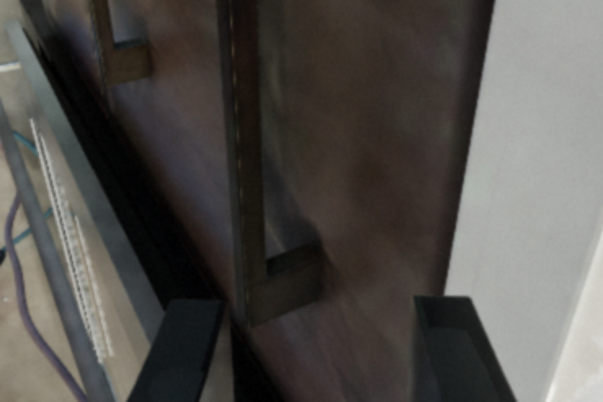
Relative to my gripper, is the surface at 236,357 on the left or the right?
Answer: left
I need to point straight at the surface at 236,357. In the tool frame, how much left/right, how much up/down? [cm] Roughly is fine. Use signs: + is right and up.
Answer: [-6, -18]
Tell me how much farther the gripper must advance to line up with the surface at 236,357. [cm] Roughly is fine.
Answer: 29
